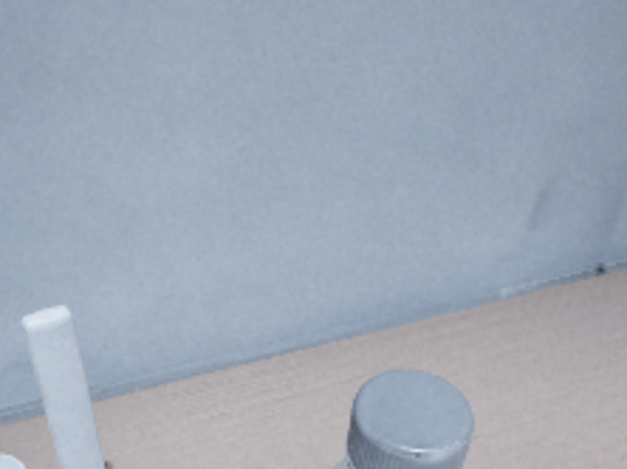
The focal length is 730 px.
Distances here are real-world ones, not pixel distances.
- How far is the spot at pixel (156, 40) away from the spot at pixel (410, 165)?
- Roughly 161 millimeters
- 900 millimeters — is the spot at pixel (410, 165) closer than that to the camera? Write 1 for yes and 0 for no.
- 1
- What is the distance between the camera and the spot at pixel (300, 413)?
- Roughly 413 millimeters
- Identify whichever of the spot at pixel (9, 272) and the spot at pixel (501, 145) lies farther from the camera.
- The spot at pixel (501, 145)
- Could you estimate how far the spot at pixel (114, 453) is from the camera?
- Roughly 380 millimeters
